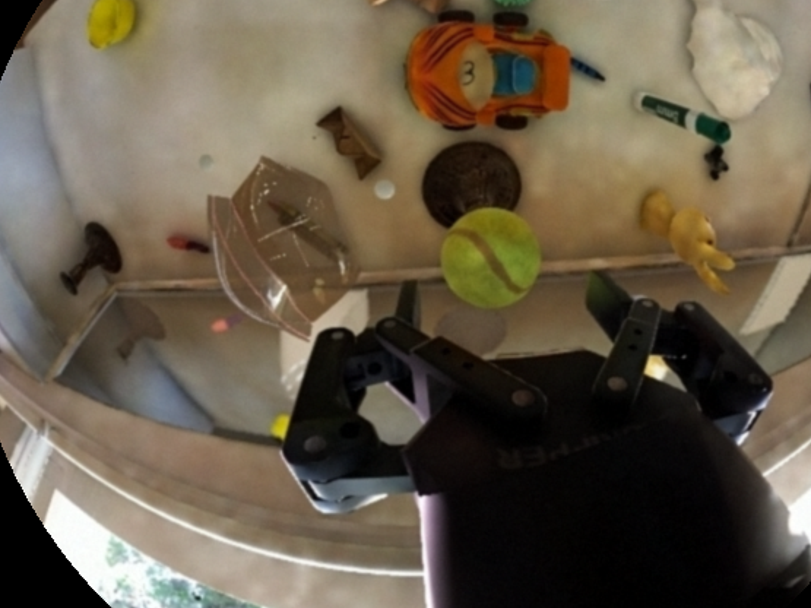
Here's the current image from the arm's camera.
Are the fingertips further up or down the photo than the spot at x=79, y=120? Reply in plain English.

In the photo, the fingertips appear further down.

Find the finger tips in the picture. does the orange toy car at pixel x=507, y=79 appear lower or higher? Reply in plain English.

In the picture, the orange toy car at pixel x=507, y=79 appears higher than the finger tips.

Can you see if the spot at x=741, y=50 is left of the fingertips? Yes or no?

No

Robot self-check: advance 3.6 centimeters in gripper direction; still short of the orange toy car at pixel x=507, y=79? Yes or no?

Yes

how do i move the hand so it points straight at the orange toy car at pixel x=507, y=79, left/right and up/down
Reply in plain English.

1.6 centimeters to the right and 11.5 centimeters up in the end effector's frame.

